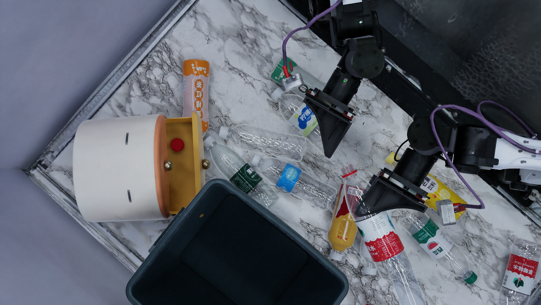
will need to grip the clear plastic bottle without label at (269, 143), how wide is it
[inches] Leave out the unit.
2.4

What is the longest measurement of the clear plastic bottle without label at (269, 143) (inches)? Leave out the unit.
7.6

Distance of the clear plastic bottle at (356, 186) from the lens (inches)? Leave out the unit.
35.0

